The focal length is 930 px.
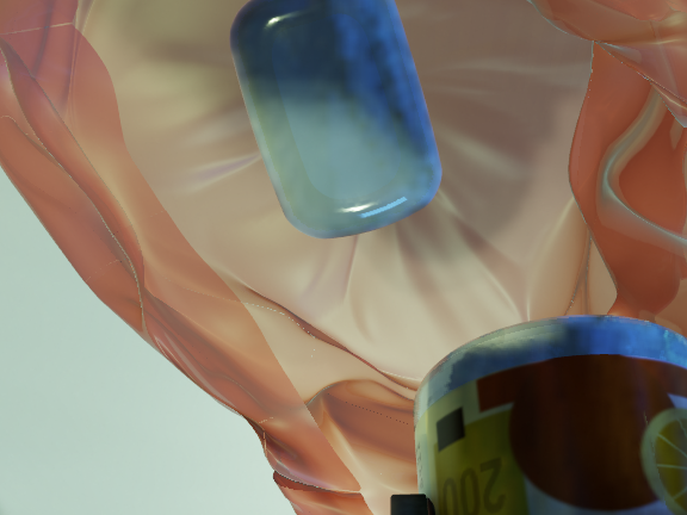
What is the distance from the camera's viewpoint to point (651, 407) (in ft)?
0.473

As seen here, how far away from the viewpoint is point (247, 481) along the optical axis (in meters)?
0.338

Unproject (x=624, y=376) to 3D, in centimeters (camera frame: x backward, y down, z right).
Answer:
(-14.6, 1.9, 4.4)

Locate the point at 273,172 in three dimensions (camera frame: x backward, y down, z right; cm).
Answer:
(-22.4, -2.0, -1.7)

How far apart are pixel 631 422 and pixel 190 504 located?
9.04 inches

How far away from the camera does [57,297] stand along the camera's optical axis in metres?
0.324

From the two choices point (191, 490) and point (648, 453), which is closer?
point (648, 453)

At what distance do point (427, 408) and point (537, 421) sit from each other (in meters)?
0.025

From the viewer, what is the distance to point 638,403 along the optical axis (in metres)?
0.144

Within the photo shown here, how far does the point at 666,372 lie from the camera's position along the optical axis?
149 millimetres

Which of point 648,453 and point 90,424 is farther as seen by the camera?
point 90,424

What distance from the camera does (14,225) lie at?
31.9cm

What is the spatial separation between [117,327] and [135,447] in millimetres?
44

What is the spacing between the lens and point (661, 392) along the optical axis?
14.6cm

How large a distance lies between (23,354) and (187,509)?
8.0 centimetres

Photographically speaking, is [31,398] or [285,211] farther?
[31,398]

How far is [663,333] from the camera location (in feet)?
0.507
